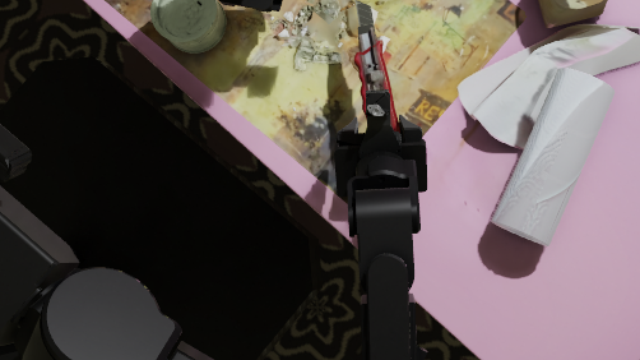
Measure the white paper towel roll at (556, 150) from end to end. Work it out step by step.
Real size ≈ 21.2 cm
Endpoints: (519, 235), (590, 74)
Size in the image = √((590 - 519)² + (235 - 74)²) = 176 px
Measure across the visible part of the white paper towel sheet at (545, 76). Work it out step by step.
Real size ≈ 21.8 cm
Endpoints: (480, 123), (619, 25)
Size in the image = √((619 - 480)² + (123 - 25)²) = 170 px
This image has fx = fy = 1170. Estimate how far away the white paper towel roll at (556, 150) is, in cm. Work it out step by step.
Depth = focal length · real size / size in the image = 1170 · 21.2 / 176 = 140.9 cm
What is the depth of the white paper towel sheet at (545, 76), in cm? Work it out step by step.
Depth = focal length · real size / size in the image = 1170 · 21.8 / 170 = 150.0 cm
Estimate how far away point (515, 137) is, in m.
1.460
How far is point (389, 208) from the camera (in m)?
1.208
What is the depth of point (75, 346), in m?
1.133
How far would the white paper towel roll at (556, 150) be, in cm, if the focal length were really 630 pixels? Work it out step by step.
Depth = focal length · real size / size in the image = 630 · 21.2 / 176 = 75.9 cm
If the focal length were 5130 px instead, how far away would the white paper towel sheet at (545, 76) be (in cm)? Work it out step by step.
Depth = focal length · real size / size in the image = 5130 · 21.8 / 170 = 657.8 cm
